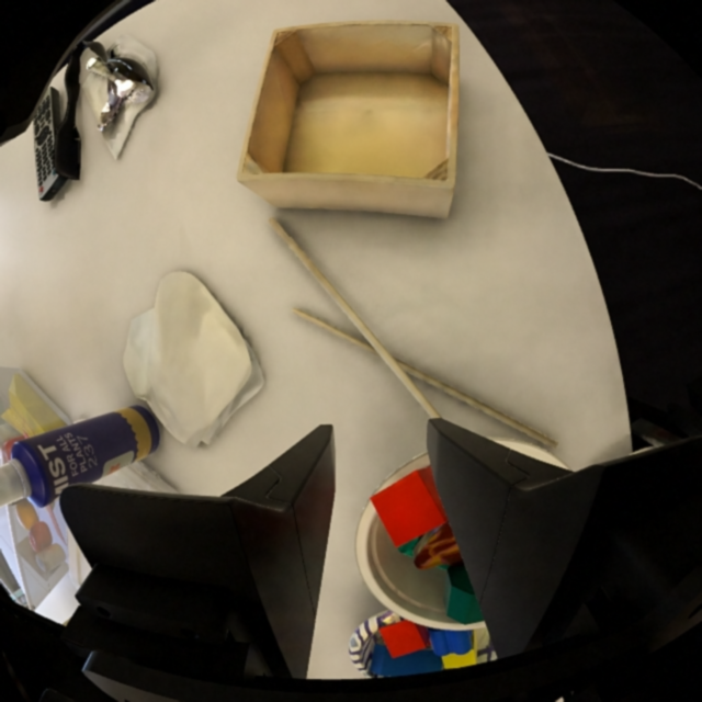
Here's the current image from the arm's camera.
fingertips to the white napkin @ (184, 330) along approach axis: 17 cm
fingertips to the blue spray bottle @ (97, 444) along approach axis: 10 cm
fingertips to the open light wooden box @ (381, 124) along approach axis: 17 cm
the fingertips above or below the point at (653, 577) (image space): above
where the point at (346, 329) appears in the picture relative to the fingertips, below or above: above
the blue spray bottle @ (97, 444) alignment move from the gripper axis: left by 20 cm, down by 7 cm
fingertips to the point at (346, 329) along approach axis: 15 cm
